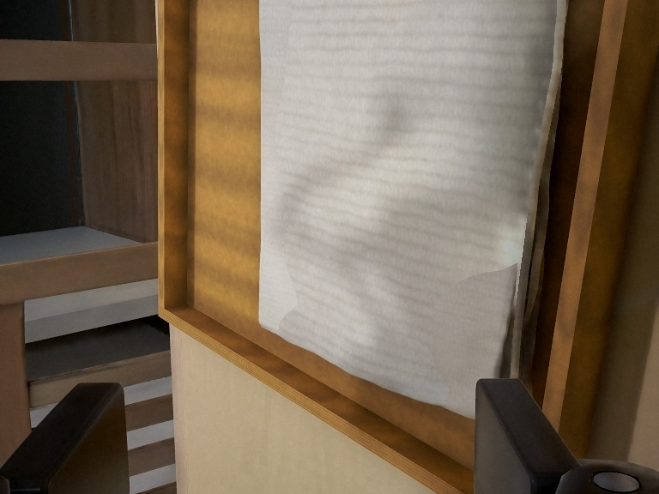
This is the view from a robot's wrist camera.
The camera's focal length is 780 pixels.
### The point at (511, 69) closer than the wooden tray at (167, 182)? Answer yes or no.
Yes

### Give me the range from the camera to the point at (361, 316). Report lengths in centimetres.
37.3 centimetres

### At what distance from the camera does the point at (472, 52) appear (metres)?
0.303 metres

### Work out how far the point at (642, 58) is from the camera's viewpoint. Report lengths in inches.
10.4 inches

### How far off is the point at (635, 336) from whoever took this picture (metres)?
0.290 metres

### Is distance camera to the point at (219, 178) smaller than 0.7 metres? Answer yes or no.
Yes

